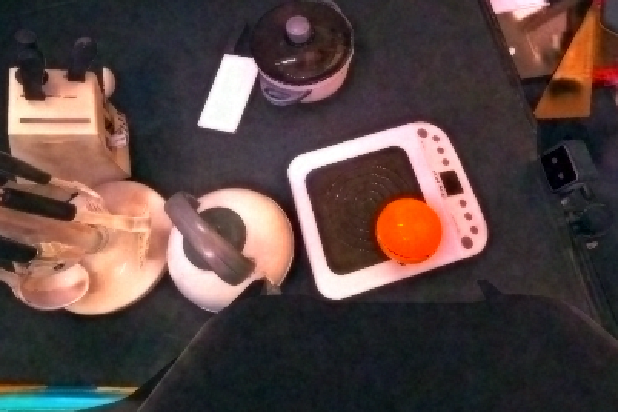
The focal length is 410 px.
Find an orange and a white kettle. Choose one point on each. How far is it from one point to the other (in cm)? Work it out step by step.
Orange: pixel (402, 220), depth: about 35.5 cm
White kettle: pixel (237, 272), depth: about 32.6 cm
Gap in the image plane: about 14.0 cm
Depth gap = 35.5 - 32.6 = 2.9 cm
Total distance = sqrt(gap in the image plane^2 + depth gap^2) = sqrt(14.0^2 + 2.9^2) = 14.3 cm
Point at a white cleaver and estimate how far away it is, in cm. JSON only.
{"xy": [234, 82], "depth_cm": 51.0}
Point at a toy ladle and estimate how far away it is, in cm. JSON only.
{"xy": [60, 289], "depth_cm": 39.3}
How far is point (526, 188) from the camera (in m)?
0.457
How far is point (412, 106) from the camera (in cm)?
49.9
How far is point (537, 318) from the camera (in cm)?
3.9
